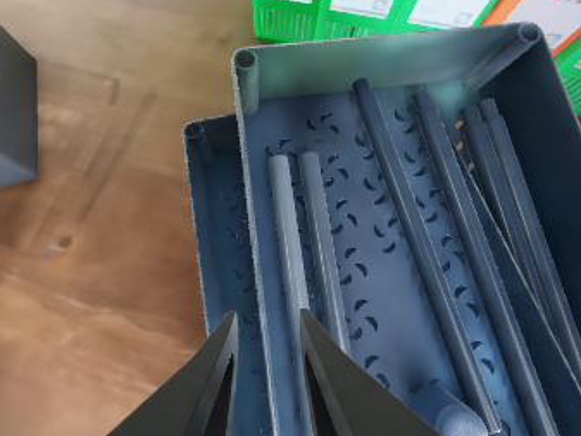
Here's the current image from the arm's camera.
On which side, left or right, of the fingers is the dark perforated tray at pixel [2, 107]?
Options: right | left
Answer:
left
How far ahead of the fingertips, along the approach axis, is the dark perforated tray at pixel [2, 107]?
Options: 0.142 metres | 0.266 metres | 0.497 metres
Answer:
0.266 metres
Tell me whether the dark perforated tray at pixel [2, 107] is above or below the gripper axis in the wrist view, and how far.
Options: 0.081 metres down | 0.081 metres up
Answer:
0.081 metres up
Relative to the gripper, is the leg at pixel [318, 211] on the left?
Options: No | Yes
Answer:
No
